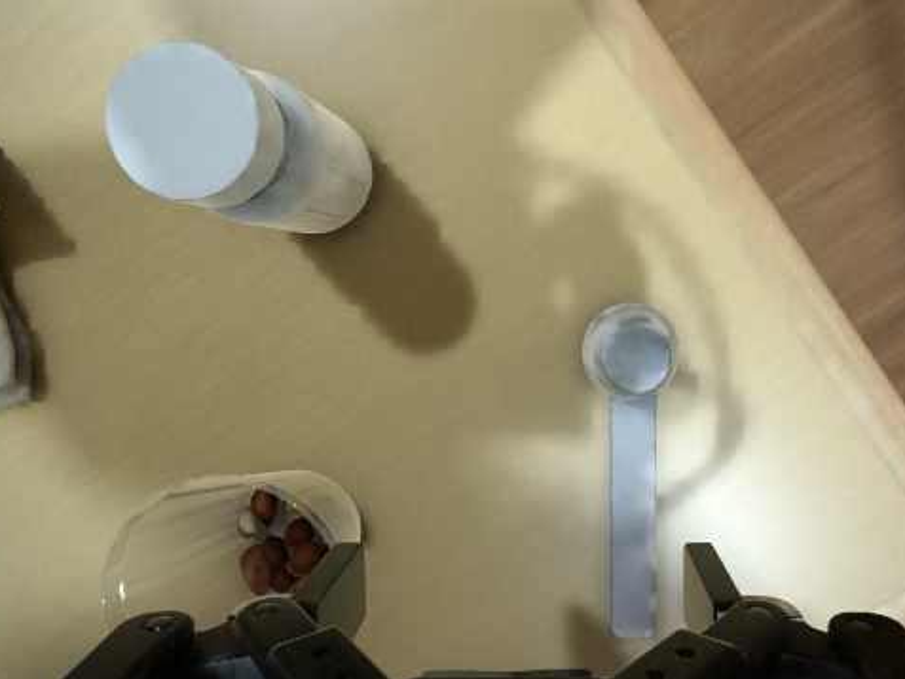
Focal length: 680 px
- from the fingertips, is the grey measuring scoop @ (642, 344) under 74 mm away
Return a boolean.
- False
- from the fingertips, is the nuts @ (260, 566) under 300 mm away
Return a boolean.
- True
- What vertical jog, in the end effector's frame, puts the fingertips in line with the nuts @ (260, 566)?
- 42 mm down
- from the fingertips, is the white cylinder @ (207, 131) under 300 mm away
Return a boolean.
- True
